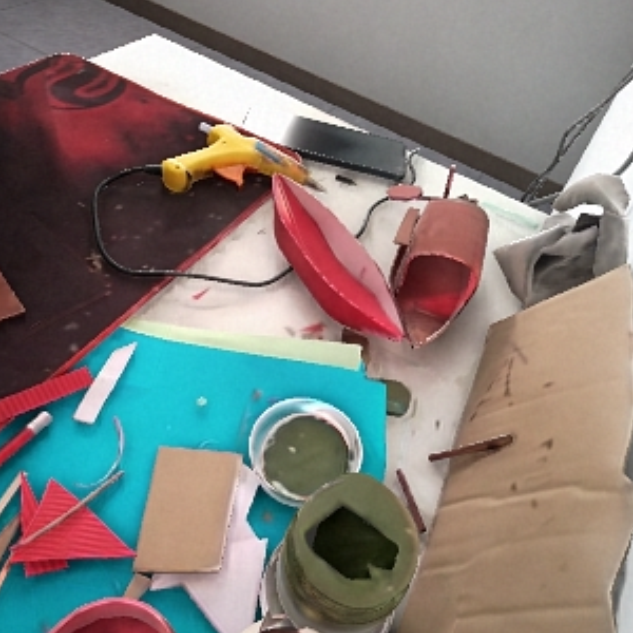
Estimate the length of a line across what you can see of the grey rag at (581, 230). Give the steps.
True size ≈ 12.0 cm
Edges: (500, 269), (626, 210)
Size in the image = √((626 - 500)² + (269 - 210)²) = 139 px
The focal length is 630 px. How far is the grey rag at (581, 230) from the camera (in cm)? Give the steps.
Depth = focal length · true size / size in the image = 630 · 12.0 / 139 = 54.4 cm
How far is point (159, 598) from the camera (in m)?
0.318
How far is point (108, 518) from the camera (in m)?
0.340
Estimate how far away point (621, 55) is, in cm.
185.4
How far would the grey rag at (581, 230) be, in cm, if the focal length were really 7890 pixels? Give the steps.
Depth = focal length · true size / size in the image = 7890 · 12.0 / 139 = 681.2 cm
